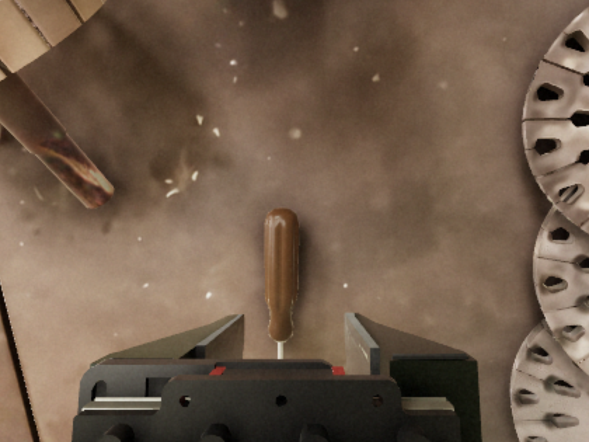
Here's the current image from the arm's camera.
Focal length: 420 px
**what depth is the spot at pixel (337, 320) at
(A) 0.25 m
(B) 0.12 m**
A

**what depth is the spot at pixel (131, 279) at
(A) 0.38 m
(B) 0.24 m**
B

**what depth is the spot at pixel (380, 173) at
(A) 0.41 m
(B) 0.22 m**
B

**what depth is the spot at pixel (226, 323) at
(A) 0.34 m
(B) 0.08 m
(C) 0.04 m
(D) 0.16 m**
D

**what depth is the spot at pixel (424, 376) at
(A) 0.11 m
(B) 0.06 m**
A

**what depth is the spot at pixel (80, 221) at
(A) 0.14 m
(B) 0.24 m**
B

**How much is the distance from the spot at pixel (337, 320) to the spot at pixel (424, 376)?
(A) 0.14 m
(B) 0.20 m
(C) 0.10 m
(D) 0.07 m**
A

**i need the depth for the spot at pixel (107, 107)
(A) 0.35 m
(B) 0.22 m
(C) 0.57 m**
B

